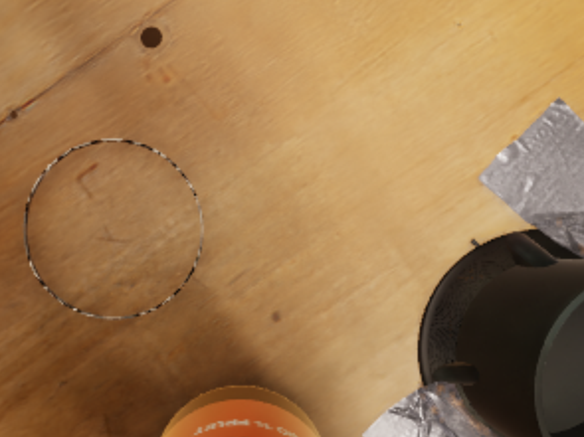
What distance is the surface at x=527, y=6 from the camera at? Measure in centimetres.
~25.1 cm.

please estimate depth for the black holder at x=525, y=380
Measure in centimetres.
~17.6 cm.

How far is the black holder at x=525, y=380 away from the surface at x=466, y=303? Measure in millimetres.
~57 mm.

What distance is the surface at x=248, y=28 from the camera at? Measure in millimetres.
~239 mm.

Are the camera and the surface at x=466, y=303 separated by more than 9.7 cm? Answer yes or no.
Yes.

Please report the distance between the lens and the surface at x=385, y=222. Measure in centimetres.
~23.9 cm.

